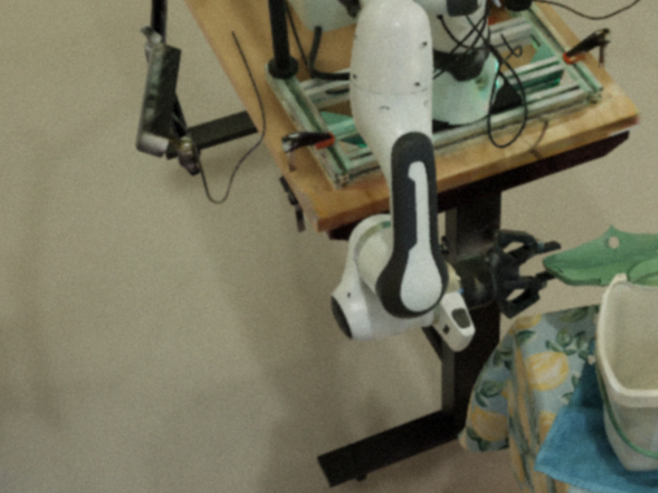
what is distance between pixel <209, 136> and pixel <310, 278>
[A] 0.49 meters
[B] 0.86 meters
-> [A] 0.49 meters
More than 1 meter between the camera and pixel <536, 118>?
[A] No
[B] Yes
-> [B] Yes
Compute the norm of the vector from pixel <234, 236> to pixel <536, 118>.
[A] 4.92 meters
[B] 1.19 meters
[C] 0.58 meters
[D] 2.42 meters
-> [B] 1.19 meters
